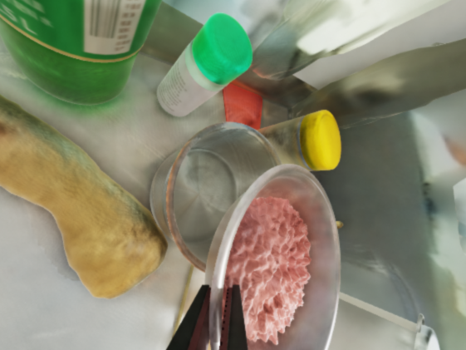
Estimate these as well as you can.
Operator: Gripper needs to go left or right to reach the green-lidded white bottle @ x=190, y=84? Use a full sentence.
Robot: The green-lidded white bottle @ x=190, y=84 is positioned to the gripper's left.
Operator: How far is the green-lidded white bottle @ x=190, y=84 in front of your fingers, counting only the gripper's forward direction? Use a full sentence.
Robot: In the gripper's forward direction, the gap from the tips to the green-lidded white bottle @ x=190, y=84 measures 8.0 centimeters.
